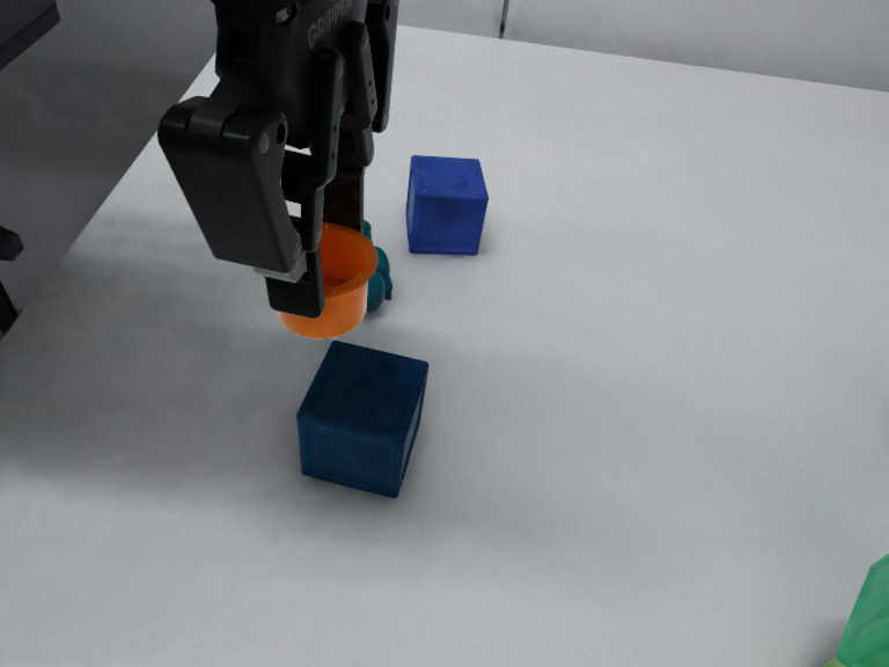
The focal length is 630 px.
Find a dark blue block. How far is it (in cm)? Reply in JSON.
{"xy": [374, 415], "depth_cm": 31.1}
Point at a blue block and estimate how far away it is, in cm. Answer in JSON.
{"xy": [433, 213], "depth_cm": 46.0}
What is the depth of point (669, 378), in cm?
42.5
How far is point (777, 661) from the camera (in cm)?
30.3
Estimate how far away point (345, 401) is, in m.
0.315
